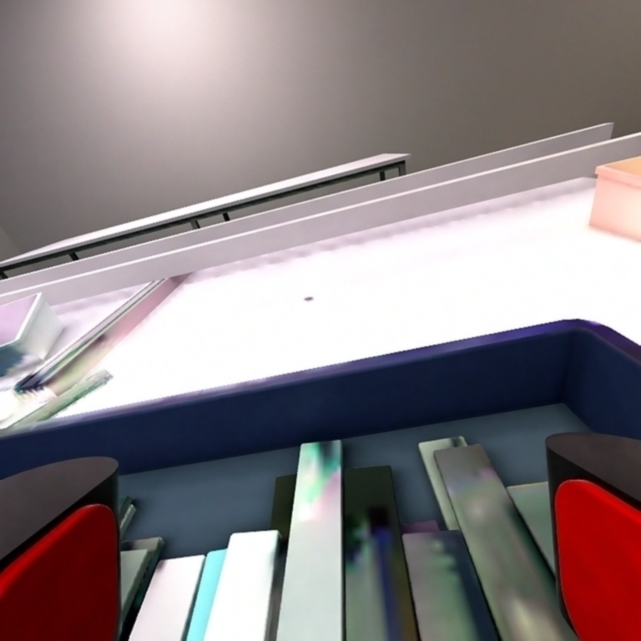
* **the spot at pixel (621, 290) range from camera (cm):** 24.2
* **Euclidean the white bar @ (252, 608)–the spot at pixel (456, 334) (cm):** 21.8
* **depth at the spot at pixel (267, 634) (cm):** 10.7
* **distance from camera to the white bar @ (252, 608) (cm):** 11.2
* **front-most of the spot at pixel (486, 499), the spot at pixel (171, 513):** spot at pixel (486, 499)
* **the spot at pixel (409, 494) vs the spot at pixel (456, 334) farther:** spot at pixel (456, 334)
